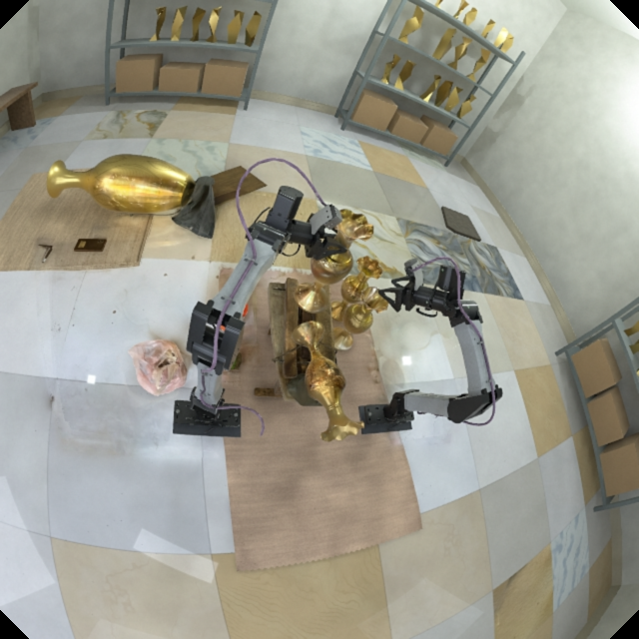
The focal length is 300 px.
more distant of pixel (69, 473) / the large brass vessel near (106, 179) ... the large brass vessel near (106, 179)
more distant of the brass vase near (317, 298) / the dark grey cloth near (200, 206) ... the dark grey cloth
more distant of pixel (282, 368) / pixel (360, 398) ... pixel (360, 398)
more distant of pixel (115, 261) / the pink plastic bag near (157, 364) ... pixel (115, 261)
more distant of pixel (248, 203) / pixel (283, 459) ... pixel (248, 203)
